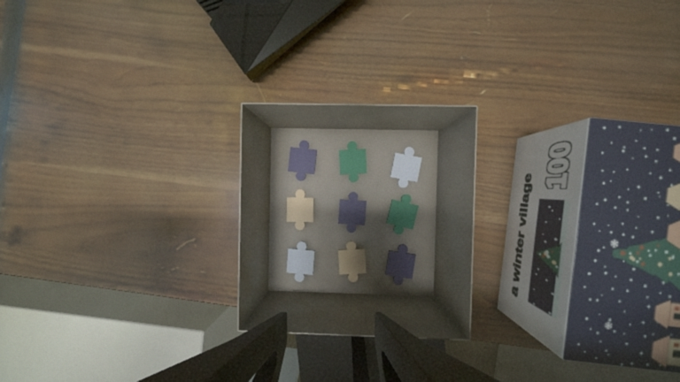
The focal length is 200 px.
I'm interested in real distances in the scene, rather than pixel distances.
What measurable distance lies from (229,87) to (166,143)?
0.079m

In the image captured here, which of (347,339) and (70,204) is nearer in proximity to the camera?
(70,204)

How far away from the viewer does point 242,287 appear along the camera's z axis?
0.134m

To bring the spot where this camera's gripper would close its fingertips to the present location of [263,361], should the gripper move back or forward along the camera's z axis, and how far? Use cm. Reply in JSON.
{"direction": "back", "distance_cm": 2.7}

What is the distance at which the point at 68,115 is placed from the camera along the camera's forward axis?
0.186m

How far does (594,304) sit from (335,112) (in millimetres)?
208

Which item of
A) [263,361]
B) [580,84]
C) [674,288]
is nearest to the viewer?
[263,361]

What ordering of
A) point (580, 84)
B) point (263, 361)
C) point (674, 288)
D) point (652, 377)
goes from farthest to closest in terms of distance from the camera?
point (652, 377), point (580, 84), point (674, 288), point (263, 361)

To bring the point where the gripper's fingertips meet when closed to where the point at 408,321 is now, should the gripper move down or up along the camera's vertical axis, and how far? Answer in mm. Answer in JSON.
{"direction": "down", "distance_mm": 34}

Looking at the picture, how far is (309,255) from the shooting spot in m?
0.178

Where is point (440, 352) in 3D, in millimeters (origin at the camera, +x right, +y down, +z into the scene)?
(26, 41, 50)

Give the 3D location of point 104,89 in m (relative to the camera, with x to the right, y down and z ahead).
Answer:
(-0.222, -0.095, 0.185)

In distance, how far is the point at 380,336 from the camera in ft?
0.253

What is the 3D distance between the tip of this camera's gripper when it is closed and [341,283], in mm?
93

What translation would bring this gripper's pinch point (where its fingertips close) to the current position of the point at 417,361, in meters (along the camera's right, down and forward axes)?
(0.022, -0.022, -0.044)

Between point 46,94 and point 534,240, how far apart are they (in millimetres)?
448

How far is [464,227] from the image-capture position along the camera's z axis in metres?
0.135

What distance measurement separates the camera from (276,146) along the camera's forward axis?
0.180 meters

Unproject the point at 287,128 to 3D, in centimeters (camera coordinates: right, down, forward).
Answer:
(-4.8, -5.7, 18.0)

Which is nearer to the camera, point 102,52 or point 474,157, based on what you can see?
point 474,157

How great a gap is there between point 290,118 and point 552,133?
19.7 centimetres

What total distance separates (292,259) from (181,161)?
0.138 meters

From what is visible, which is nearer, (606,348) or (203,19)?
(606,348)

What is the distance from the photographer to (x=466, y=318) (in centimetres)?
13.1

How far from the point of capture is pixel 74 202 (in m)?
0.187

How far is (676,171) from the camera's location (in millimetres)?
123

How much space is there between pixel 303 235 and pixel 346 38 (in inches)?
7.27
